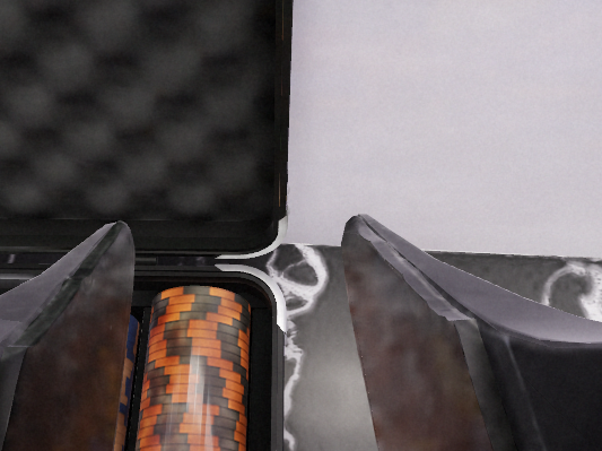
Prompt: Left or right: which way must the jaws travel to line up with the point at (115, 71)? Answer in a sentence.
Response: Horizontally, the point at (115, 71) is offset from the gripper to the left.

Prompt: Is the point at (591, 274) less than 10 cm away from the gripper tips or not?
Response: No

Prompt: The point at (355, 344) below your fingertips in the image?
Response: Yes.

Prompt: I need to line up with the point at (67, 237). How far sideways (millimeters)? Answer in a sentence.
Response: The left-right offset of the point at (67, 237) with respect to the end effector is 66 mm to the left.

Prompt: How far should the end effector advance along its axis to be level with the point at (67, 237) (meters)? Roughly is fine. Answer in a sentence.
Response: The along-axis distance from the fingertips to the point at (67, 237) works out to 0.06 m.

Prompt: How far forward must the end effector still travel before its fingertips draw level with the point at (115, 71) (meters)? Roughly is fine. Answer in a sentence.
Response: Ignoring sideways offset, the point at (115, 71) is ahead of the fingertips along the gripper's axis by 0.07 m.

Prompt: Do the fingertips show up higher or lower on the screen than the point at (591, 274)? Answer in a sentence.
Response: In the photo, the fingertips appear higher than the point at (591, 274).

